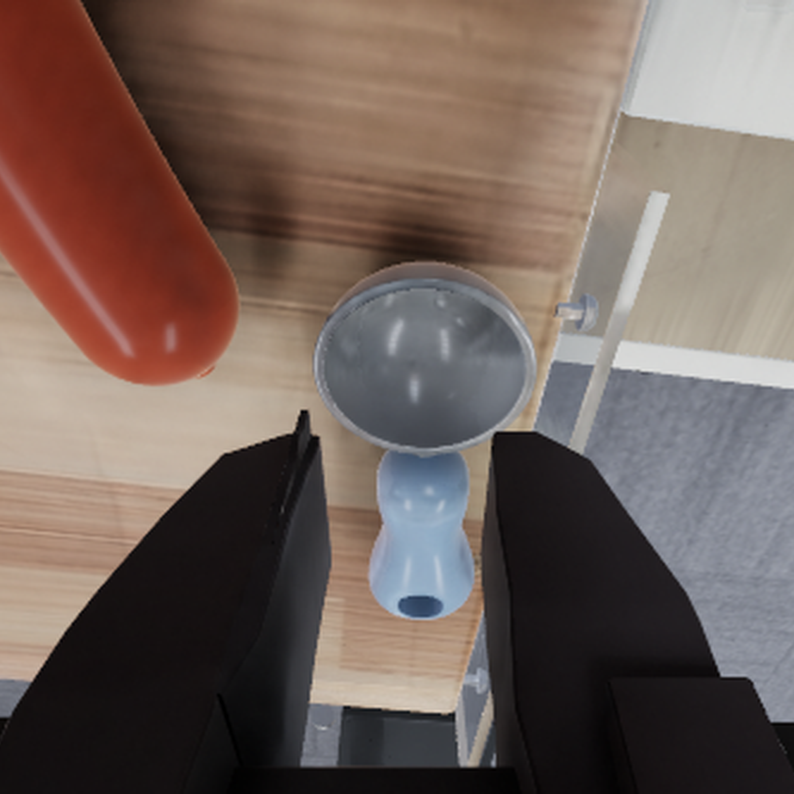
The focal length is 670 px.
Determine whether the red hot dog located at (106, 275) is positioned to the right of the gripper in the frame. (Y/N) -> N
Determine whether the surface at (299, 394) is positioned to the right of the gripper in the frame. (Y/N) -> N
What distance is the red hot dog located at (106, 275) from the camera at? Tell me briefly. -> Roughly 9.1 cm.
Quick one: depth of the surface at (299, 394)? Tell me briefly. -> Looks like 13.4 cm.
